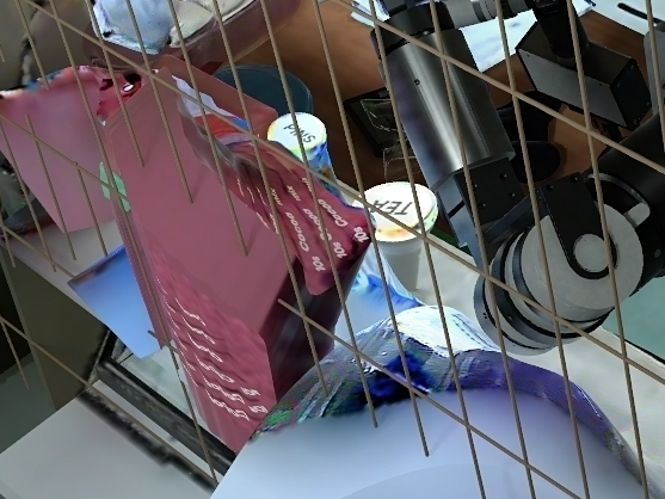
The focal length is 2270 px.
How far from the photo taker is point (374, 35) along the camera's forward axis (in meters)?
2.099

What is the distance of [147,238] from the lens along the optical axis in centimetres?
194.2

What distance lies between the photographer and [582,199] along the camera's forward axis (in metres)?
1.939

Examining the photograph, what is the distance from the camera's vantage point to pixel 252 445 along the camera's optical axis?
1.936m

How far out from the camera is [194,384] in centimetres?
208.2

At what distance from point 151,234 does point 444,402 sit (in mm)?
286

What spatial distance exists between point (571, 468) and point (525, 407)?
77mm

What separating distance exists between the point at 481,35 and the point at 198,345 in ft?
3.270

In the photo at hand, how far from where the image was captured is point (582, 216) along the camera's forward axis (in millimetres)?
1935

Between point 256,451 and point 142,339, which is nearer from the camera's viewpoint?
point 256,451

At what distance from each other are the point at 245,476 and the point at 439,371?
0.190 metres

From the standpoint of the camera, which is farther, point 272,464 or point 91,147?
point 91,147

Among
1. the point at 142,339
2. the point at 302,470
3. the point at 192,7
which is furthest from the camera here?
the point at 192,7

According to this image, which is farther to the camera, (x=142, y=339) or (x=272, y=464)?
(x=142, y=339)

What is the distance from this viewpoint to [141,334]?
2209 millimetres

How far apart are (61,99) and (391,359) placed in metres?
0.508

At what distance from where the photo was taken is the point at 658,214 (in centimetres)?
199.2

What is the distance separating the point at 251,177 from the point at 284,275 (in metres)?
0.172

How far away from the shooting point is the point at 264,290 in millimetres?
1905

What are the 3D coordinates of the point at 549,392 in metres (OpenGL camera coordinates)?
(0.183, -0.120, -1.919)

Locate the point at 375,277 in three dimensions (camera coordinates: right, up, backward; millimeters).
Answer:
(39, -26, -2077)

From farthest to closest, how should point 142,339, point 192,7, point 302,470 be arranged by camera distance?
1. point 192,7
2. point 142,339
3. point 302,470

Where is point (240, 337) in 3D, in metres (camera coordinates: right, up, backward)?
(-0.078, -0.074, -1.924)
